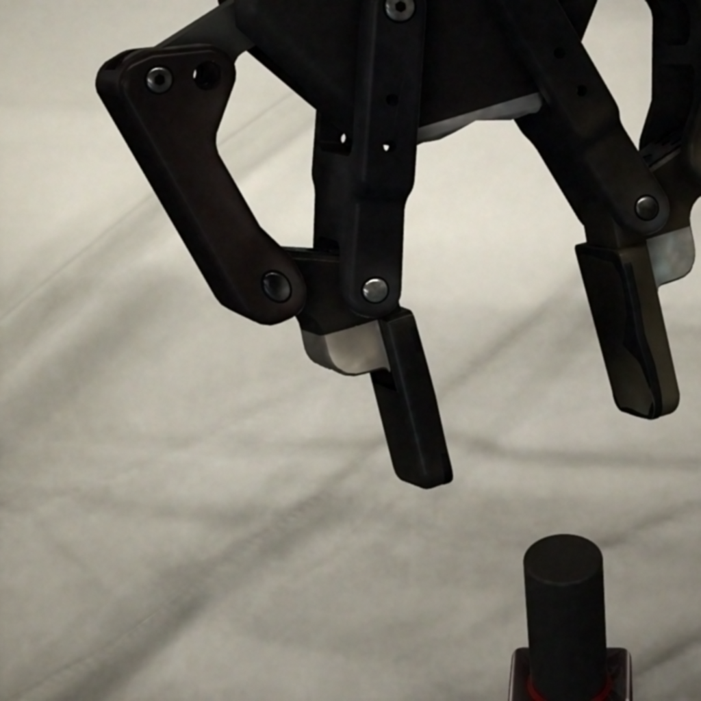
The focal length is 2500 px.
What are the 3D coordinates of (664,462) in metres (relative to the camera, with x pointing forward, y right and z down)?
(0.681, 0.086, 0.031)

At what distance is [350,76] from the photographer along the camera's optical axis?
0.50 metres

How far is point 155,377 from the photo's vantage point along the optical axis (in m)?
0.74

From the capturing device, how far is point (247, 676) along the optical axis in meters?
0.63

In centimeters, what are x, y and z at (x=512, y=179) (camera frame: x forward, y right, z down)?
(80.9, 5.2, -5.5)

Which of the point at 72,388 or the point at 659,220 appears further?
the point at 72,388

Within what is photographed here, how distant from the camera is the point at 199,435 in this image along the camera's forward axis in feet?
2.32

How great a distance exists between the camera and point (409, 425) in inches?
20.16

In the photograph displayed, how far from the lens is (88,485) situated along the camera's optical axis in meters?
0.69

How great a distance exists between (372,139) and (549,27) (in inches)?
1.71

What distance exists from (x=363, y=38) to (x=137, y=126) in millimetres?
48

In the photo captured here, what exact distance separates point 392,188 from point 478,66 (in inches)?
1.26

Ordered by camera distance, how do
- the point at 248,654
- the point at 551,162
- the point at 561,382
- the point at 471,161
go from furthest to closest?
1. the point at 471,161
2. the point at 561,382
3. the point at 248,654
4. the point at 551,162

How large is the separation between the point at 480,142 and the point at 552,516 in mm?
200

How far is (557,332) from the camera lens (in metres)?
0.72

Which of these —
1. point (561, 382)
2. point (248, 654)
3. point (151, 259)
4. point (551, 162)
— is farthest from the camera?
point (151, 259)

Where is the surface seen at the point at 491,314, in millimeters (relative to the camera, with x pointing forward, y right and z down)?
(747, 42, -11)

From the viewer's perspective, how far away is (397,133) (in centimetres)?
49.7

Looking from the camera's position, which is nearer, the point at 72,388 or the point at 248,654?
the point at 248,654

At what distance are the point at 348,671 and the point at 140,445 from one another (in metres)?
0.12

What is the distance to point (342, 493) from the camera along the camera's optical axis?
671 millimetres

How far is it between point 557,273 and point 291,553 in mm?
152

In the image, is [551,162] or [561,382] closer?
[551,162]
